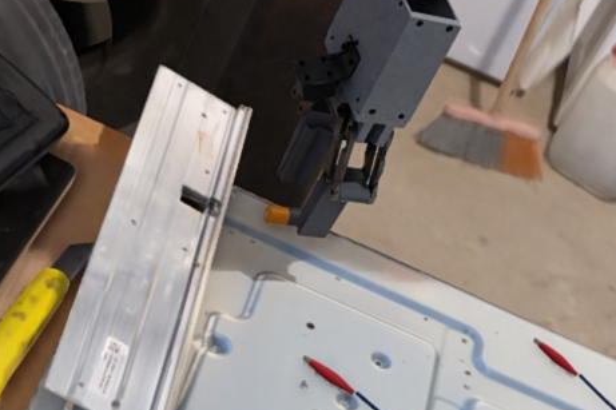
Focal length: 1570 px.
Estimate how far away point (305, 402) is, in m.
1.076
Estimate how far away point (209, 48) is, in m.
1.517
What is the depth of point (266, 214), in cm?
118.8
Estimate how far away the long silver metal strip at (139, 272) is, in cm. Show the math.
Actual size ≈ 8.6 cm
Opposite edges: (89, 259), (204, 290)
Size in the image = √((204 - 89)² + (290 - 259)²) = 119 px
Depth = focal length · actual size / size in the image = 1570 · 8.6 / 119 = 113.5 cm
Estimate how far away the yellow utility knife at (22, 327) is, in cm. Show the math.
Actual size ≈ 2.5 cm
Opposite edges: (5, 316), (37, 337)
Size in the image = √((37 - 5)² + (337 - 316)²) = 38 px
Depth = focal length · actual size / size in the image = 1570 · 2.5 / 38 = 103.3 cm
